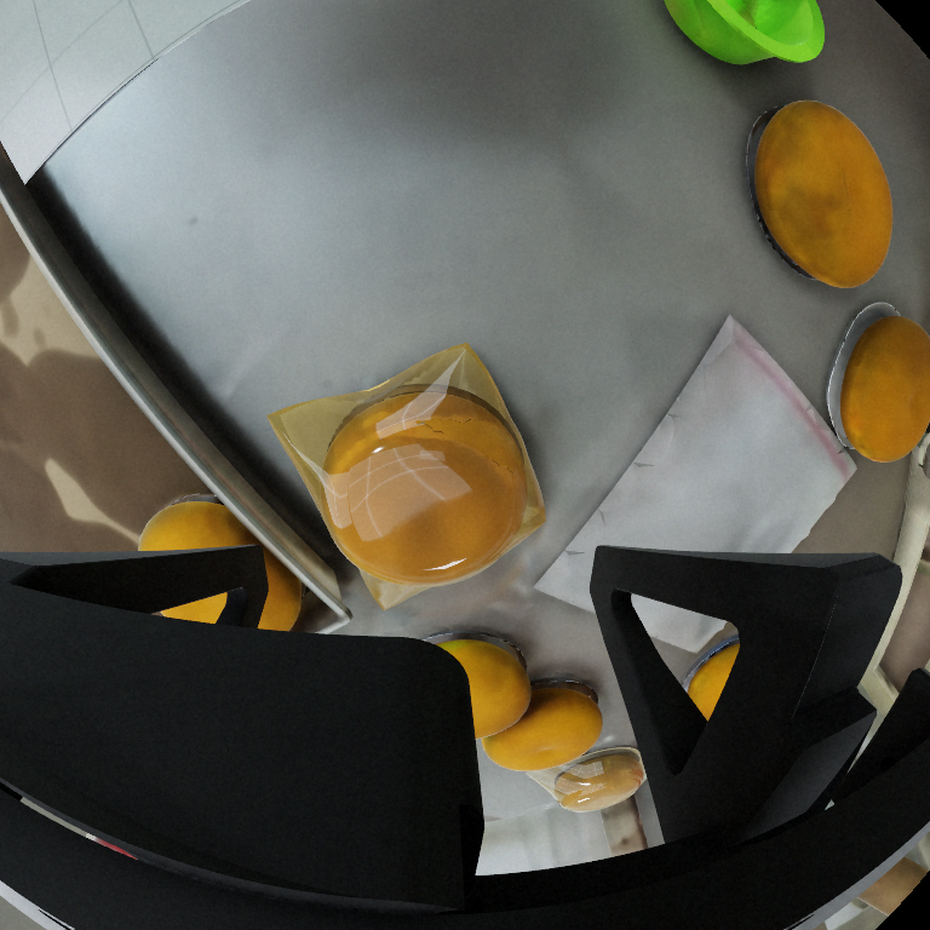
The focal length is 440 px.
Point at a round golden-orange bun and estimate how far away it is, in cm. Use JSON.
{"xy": [830, 235], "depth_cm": 10.7}
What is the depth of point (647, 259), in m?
0.149
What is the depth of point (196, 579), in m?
0.077
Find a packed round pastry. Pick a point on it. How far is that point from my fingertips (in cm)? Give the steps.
Where the fingertips would meet: at (428, 572), depth ≈ 11.4 cm
Packed round pastry: at (432, 509), depth ≈ 15.5 cm
Ahead = object depth - fingertip depth = 15.5 - 11.4 = 4.1 cm
Right of the fingertips ≈ 0.1 cm
Down from the fingertips ≈ -1.3 cm
Total distance = sqrt(ahead^2 + right^2 + down^2) = sqrt(4.1^2 + 0.1^2 + (-1.3)^2) = 4.3 cm
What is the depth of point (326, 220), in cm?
14.5
